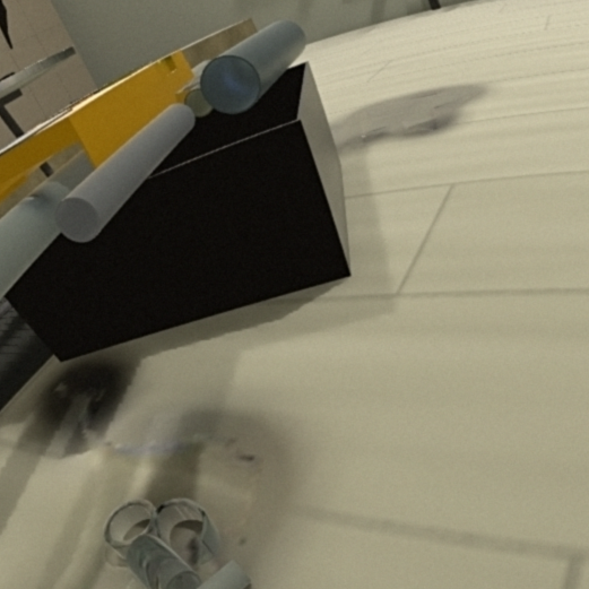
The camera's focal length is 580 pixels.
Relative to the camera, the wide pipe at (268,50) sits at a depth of 587 millimetres.
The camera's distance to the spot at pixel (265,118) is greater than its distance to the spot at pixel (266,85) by 180 millimetres.
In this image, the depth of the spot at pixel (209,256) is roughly 492 millimetres.
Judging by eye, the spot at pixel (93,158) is 428 millimetres from the camera.
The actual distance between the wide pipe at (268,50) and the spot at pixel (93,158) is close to 256 millimetres.
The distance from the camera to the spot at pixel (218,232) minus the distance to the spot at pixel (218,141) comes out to -278 millimetres.
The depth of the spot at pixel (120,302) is 527 millimetres.
